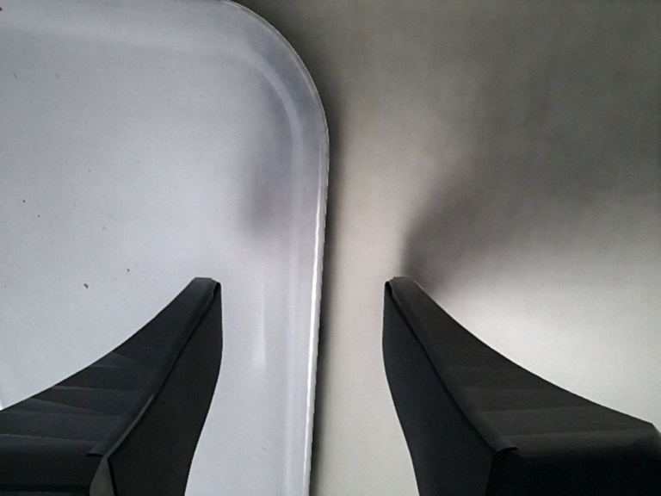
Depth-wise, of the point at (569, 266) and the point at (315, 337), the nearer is the point at (569, 266).
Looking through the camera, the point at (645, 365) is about 5 in away.
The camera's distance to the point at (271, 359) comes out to 6 in.
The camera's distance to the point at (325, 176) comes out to 5 in.
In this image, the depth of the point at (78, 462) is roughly 2 in.
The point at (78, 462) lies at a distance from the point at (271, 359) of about 4 in.
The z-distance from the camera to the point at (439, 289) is 5 in.
